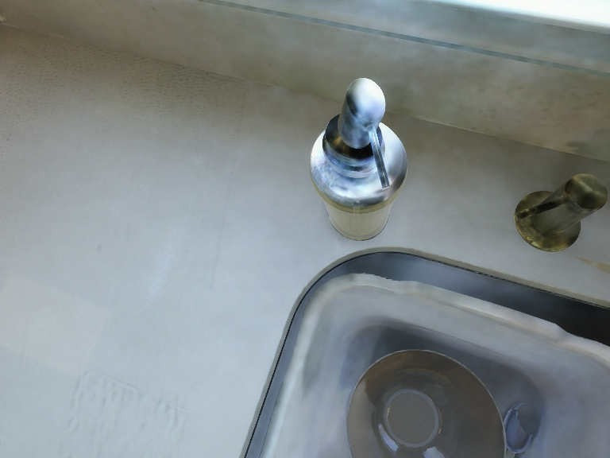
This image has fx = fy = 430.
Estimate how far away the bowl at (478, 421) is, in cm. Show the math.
True size ~ 15.7 cm
Opposite edges: (348, 403), (496, 403)
Size in the image = 496 - 348 = 148 px
Distance = focal length * true size / size in the image = 430 * 15.7 / 148 = 45.6 cm
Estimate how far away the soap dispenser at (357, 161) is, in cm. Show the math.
True size ~ 6.6 cm
Opposite edges: (310, 180), (402, 144)
Size in the image = sqrt((402 - 310)**2 + (180 - 144)**2) = 99 px
Distance = focal length * true size / size in the image = 430 * 6.6 / 99 = 28.7 cm
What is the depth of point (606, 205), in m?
0.369
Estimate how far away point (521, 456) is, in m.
0.508
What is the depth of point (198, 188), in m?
0.427
